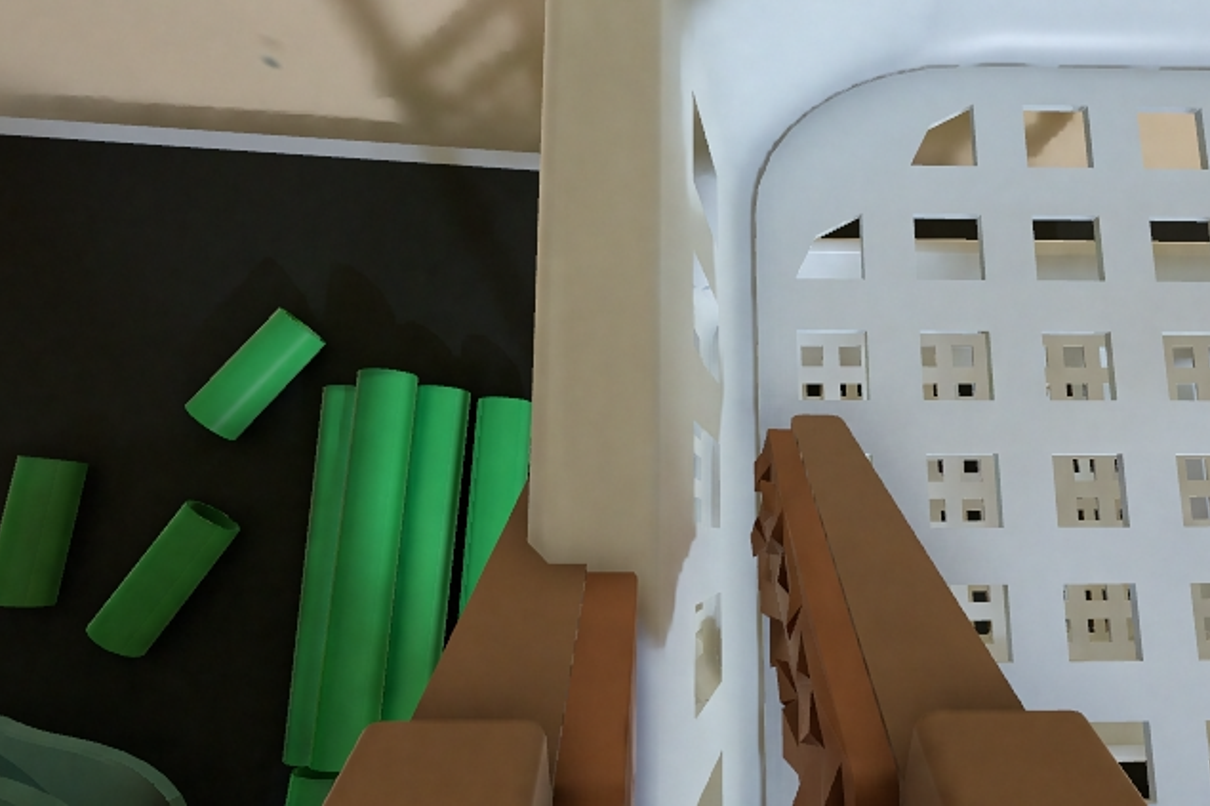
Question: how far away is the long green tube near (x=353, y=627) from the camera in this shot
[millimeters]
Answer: 390mm

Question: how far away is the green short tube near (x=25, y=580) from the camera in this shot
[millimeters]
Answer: 409mm

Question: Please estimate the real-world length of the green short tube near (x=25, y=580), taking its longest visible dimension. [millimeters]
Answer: 75mm

